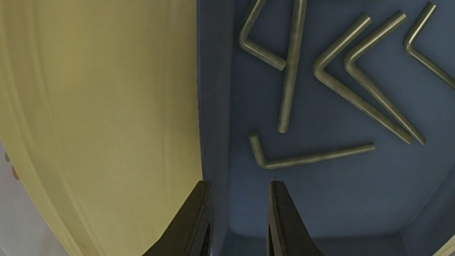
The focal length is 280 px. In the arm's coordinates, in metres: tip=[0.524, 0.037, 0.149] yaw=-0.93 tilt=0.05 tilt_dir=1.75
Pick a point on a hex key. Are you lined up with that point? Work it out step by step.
Hex key: pixel (411, 49)
Where the gripper would land: (249, 107)
Error right in the picture ≈ 0.077 m
Error up in the picture ≈ 0.041 m
Picture right, in the arm's axes = (cos(yaw), sin(yaw)) = (cos(-0.93), sin(-0.93)) = (0.598, -0.802)
Picture up, in the arm's axes = (-sin(yaw), cos(yaw)) = (0.802, 0.598)
Move = error right × picture right + error up × picture up = 0.077 × (0.598, -0.802) + 0.041 × (0.802, 0.598) = (0.079, -0.037) m
Target = tip + move = (0.524, 0.037) + (0.079, -0.037) = (0.603, 0.000) m
Length of the move = √(0.079² + (-0.037)²) = 0.087 m
Lined up (within 0.02 m)? 0.087 ≥ 0.02, so no
